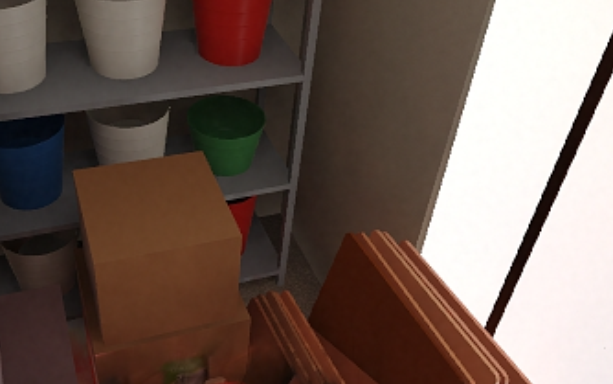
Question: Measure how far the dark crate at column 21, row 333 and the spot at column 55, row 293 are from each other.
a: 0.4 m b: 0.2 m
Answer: b

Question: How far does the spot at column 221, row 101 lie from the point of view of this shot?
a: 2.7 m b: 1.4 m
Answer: a

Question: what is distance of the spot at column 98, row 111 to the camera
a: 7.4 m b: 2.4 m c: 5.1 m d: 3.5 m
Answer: b

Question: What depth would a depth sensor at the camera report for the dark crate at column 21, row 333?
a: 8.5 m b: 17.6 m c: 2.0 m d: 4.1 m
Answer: c

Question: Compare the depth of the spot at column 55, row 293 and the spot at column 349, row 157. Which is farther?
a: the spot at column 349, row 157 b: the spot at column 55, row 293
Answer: a

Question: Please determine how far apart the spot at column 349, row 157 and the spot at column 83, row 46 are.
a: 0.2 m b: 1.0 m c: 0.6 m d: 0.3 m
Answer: b

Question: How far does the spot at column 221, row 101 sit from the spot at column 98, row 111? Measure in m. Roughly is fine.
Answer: 0.5 m

